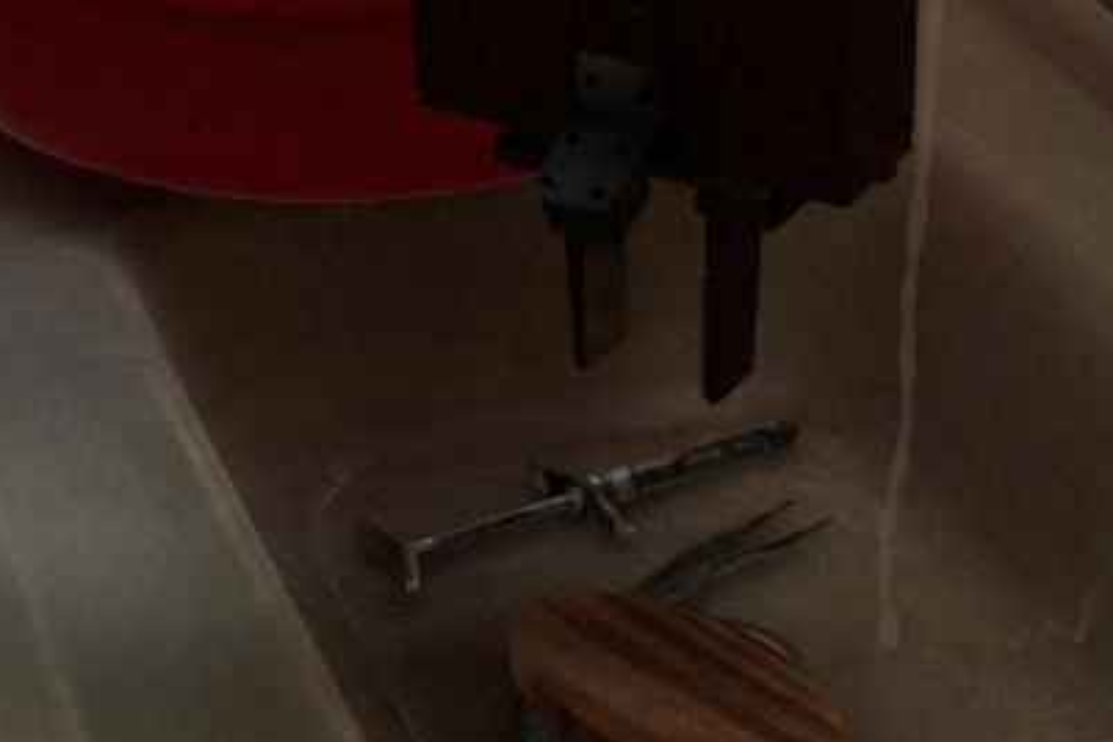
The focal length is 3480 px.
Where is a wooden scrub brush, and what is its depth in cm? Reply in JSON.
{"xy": [715, 688], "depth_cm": 104.9}
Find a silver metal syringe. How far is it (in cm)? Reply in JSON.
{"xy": [613, 488], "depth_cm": 121.4}
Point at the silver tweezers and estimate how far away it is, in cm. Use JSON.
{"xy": [690, 563], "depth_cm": 117.7}
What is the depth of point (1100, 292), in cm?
116.1
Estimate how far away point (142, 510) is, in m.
1.011
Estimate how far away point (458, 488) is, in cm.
123.4
